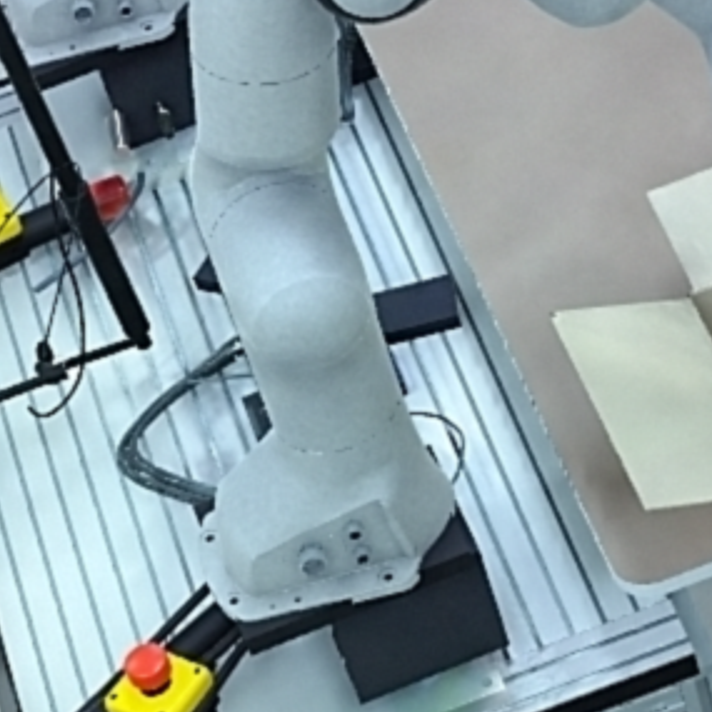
Comparing the surface at 708,368 with the surface at 113,378, the object at greater depth is the surface at 113,378.
Seen from the camera, the surface at 598,375 lies at a depth of 294 cm.
Of the surface at 278,493 and the surface at 480,78, the one nearer the lens is the surface at 278,493.
The camera depth at the surface at 378,680 is 311 cm.
A string stretched from the surface at 708,368 to the surface at 598,375 would measure 10 cm.
The camera depth at the surface at 625,513 is 303 cm.
The vector from the surface at 625,513 to the surface at 378,680 has a length of 27 cm.
As the crow flies, the surface at 278,493 to the surface at 480,78 is 64 cm.
